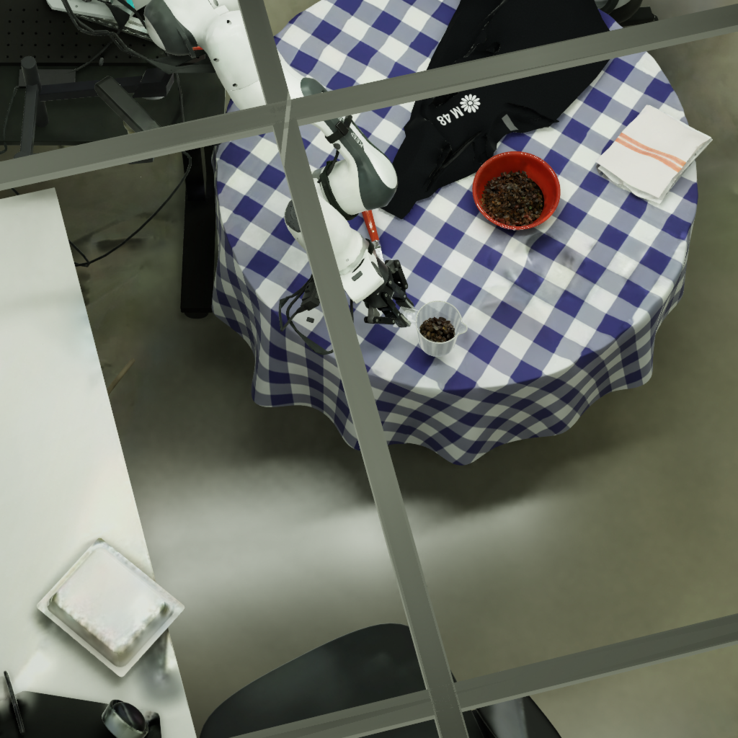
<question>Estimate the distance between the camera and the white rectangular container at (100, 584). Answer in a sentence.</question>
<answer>The distance from the camera to the white rectangular container at (100, 584) is 13.4 feet.</answer>
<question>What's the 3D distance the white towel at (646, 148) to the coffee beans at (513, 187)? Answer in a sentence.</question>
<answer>The distance from the white towel at (646, 148) to the coffee beans at (513, 187) is 0.9 feet.</answer>
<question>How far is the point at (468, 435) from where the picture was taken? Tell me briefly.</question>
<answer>The scene depth at the point at (468, 435) is 14.7 feet.</answer>
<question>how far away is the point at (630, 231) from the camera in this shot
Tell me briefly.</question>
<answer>The depth of the point at (630, 231) is 14.6 feet.</answer>
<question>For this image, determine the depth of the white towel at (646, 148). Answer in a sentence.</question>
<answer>The z-distance from the camera to the white towel at (646, 148) is 14.8 feet.</answer>
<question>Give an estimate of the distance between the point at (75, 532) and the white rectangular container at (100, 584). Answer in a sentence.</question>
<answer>Going straight from the point at (75, 532) to the white rectangular container at (100, 584) covers 0.5 feet.</answer>
